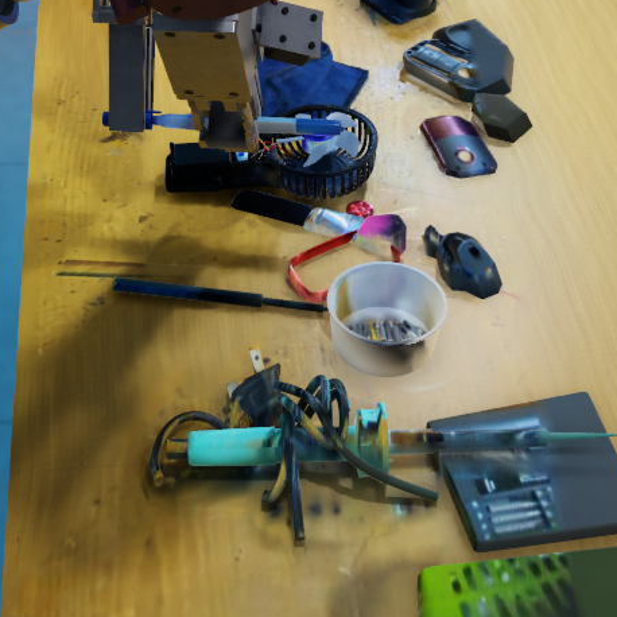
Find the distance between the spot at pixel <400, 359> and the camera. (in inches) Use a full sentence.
Measured from the camera, the spot at pixel <400, 359> is 30.2 inches away.
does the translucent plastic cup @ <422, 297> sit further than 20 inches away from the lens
yes
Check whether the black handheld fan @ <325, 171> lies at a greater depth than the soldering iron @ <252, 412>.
yes
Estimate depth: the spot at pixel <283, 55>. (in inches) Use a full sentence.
Judging by eye, the spot at pixel <283, 55> is 28.3 inches from the camera.
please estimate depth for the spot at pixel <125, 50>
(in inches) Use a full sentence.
Looking through the camera, the spot at pixel <125, 50> is about 32.4 inches away.
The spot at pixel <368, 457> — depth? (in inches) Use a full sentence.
Judging by eye, the spot at pixel <368, 457> is 27.8 inches from the camera.
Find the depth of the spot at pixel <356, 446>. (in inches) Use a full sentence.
From the viewpoint of this photo, the spot at pixel <356, 446> is 28.1 inches away.
